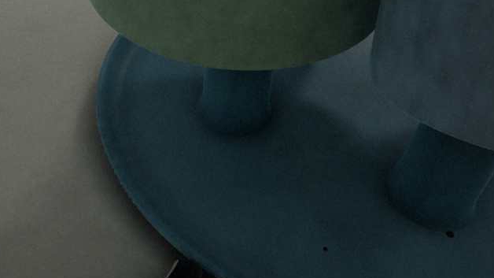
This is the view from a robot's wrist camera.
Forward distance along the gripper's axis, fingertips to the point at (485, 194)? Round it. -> 0.03 m
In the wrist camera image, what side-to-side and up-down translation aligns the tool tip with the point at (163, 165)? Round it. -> 0.06 m left; 0.02 m up
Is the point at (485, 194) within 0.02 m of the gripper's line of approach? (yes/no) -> no
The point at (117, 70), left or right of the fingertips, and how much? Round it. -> 0.08 m left
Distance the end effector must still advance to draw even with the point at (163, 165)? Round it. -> 0.03 m
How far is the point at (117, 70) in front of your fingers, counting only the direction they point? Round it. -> 0.07 m
